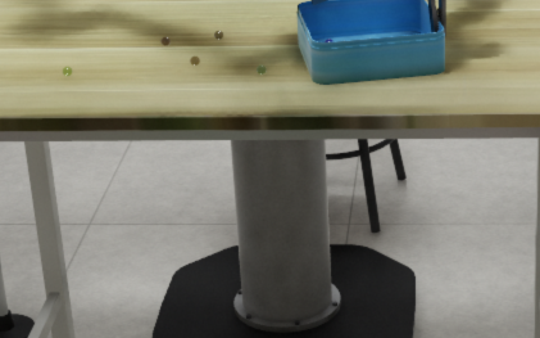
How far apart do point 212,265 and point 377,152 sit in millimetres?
730

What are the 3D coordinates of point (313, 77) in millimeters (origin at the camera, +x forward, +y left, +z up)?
(2020, -61, 128)

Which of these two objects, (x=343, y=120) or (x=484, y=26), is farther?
(x=484, y=26)

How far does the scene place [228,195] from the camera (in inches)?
134.66

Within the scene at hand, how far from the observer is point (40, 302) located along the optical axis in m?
3.007

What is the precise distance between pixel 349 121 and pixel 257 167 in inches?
29.91

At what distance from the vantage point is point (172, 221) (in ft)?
10.872

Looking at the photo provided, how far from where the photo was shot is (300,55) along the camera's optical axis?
2.126 meters

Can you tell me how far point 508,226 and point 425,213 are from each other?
19.8 centimetres

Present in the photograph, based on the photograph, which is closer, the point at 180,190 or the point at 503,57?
the point at 503,57

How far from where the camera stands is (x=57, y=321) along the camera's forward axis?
2.710m

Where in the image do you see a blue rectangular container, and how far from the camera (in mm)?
(403, 39), 1997 mm

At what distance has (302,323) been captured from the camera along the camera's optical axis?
2.777 meters

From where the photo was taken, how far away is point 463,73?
2.022 m

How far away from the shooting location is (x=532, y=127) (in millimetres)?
1948

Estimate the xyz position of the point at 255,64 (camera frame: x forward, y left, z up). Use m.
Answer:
(2.102, 0.021, 0.152)

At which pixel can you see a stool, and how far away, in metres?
(367,186), 3.169 metres

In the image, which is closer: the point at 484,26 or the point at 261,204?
the point at 484,26

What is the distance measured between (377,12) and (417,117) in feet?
1.078
